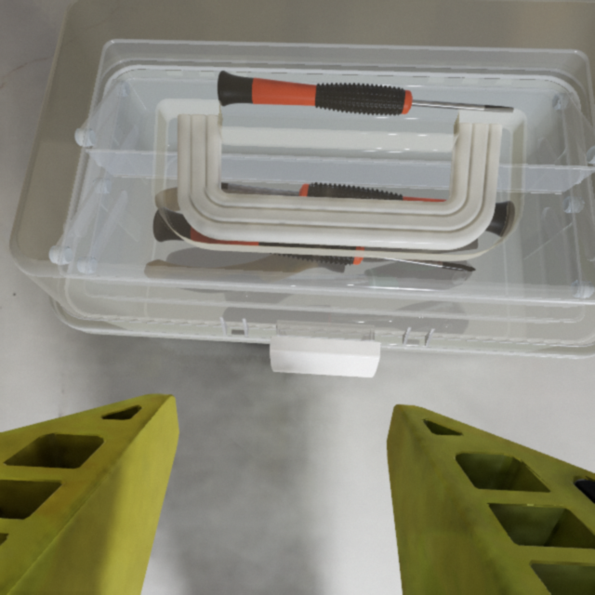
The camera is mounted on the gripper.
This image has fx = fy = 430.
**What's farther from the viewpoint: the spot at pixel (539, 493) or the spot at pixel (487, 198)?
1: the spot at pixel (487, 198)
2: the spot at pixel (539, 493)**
1

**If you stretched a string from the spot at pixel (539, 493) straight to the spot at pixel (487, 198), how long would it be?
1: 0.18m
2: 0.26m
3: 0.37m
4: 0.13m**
4

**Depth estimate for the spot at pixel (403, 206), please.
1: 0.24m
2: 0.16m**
2

